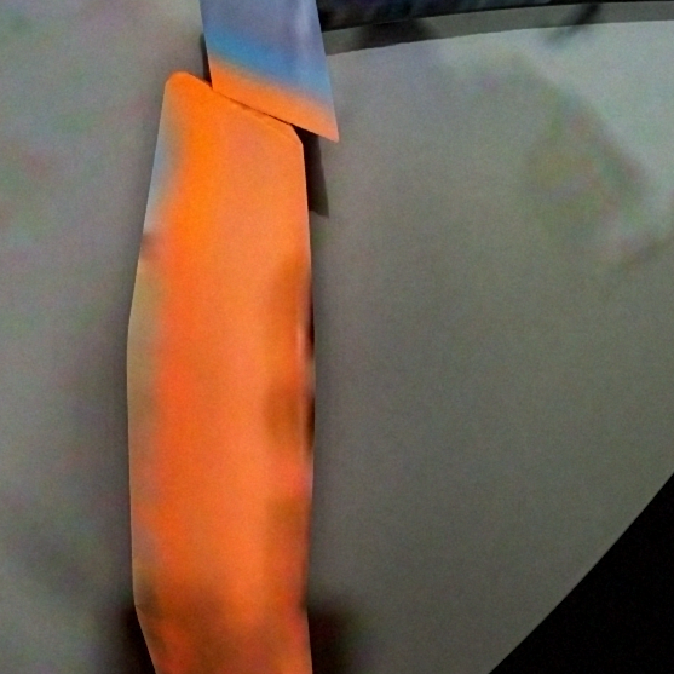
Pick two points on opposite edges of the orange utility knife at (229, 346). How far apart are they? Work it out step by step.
Real size ≈ 3.1 cm
Edges: (127, 343), (314, 350)
Size in pixels = √((314 − 127)² + (350 − 343)²) = 187 px
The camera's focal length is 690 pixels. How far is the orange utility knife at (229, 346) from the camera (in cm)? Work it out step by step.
Depth = focal length × real size / size in pixels = 690 × 3.1 / 187 = 11.4 cm
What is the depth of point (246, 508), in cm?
11.4
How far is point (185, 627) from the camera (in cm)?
11.5
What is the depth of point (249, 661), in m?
0.12
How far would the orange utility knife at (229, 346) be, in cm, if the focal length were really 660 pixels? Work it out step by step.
Depth = focal length × real size / size in pixels = 660 × 3.1 / 187 = 10.9 cm
